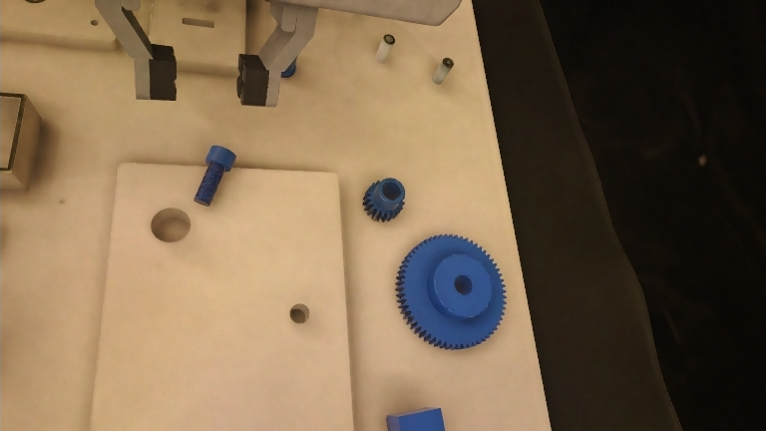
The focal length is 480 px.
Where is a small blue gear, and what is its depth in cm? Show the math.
Location: (390, 190)
Edges: (369, 186), (399, 212)
Apparent span = sqrt((399 - 369)**2 + (212 - 186)**2) = 40 px
True span ~ 2.2 cm
Depth = focal length * true span / apparent span = 480 * 2.2 / 40 = 26.4 cm
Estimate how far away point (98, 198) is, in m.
0.230
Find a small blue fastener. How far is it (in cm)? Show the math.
Location: (221, 162)
Edges: (201, 204), (225, 147)
Apparent span = sqrt((225 - 201)**2 + (204 - 147)**2) = 62 px
True span ~ 2.9 cm
Depth = focal length * true span / apparent span = 480 * 2.9 / 62 = 22.5 cm
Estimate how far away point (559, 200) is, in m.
0.318
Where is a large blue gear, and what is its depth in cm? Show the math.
Location: (448, 266)
Edges: (420, 242), (480, 343)
Apparent span = sqrt((480 - 420)**2 + (343 - 242)**2) = 117 px
True span ~ 6.2 cm
Depth = focal length * true span / apparent span = 480 * 6.2 / 117 = 25.4 cm
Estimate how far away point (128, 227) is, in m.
0.217
